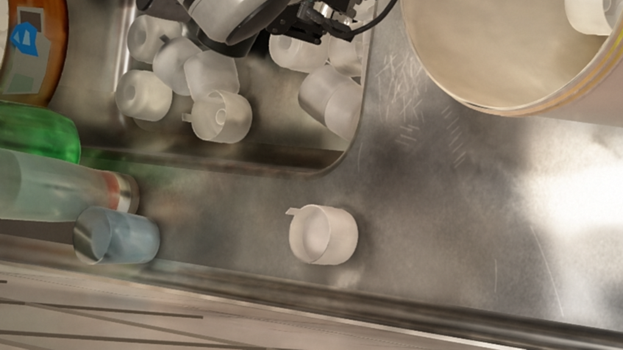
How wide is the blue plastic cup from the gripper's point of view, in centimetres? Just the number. 5
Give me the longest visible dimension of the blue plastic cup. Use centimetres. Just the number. 9
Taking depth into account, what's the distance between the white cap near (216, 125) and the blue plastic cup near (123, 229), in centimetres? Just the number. 21
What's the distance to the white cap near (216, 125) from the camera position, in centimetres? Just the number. 227
